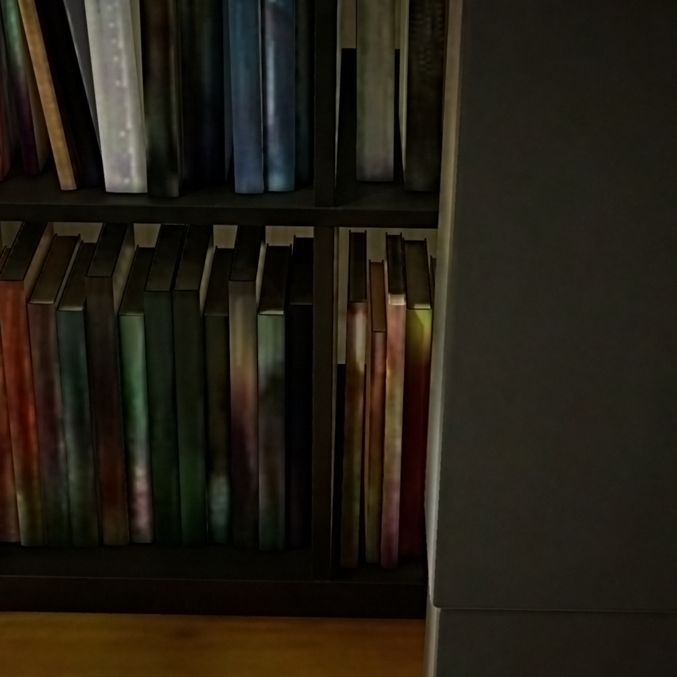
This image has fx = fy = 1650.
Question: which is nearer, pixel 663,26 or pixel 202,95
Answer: Pixel 663,26

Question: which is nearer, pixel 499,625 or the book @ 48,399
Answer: Pixel 499,625

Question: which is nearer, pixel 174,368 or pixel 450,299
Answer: Pixel 450,299

